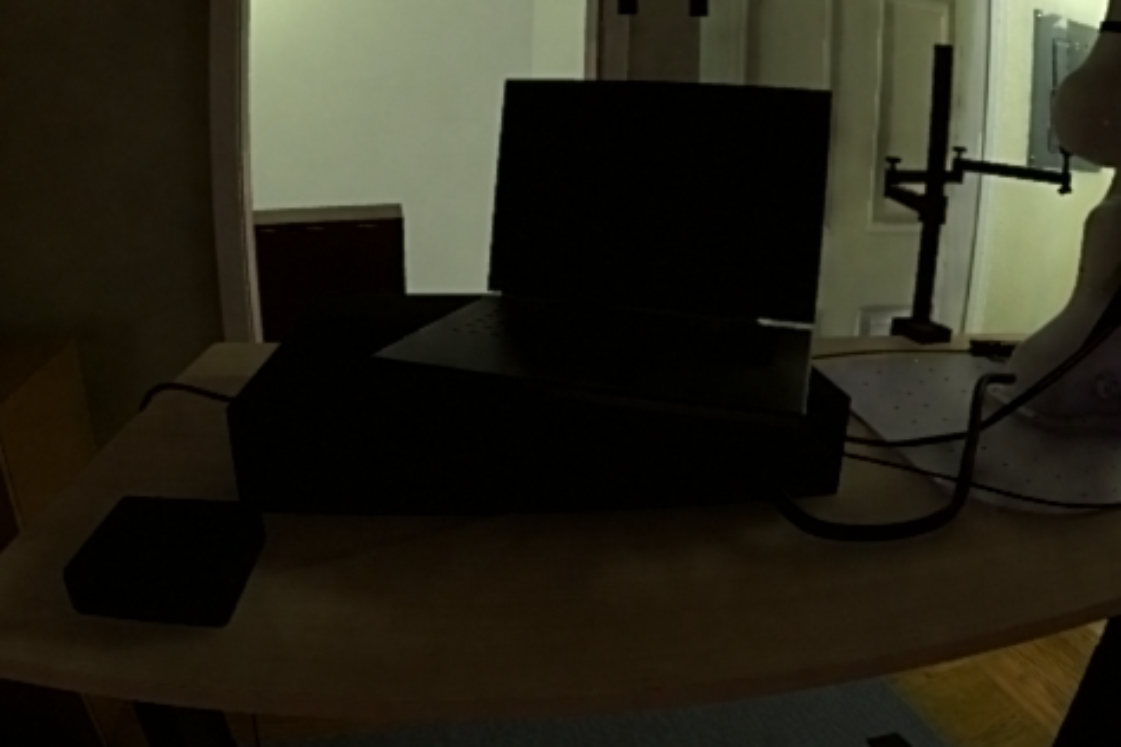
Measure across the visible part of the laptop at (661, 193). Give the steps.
Physical size: about 33.7 cm
Edges: (497, 180), (825, 207)
Apparent size = sqrt((825 - 497)^2 + (207 - 180)^2) = 329 px
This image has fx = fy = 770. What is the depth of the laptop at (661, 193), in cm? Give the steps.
Distance = focal length * physical size / apparent size = 770 * 33.7 / 329 = 78.9 cm
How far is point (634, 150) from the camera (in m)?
0.756
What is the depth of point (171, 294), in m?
1.473
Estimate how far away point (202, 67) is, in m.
1.377
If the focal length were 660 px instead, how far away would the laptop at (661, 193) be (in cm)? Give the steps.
Distance = focal length * physical size / apparent size = 660 * 33.7 / 329 = 67.6 cm
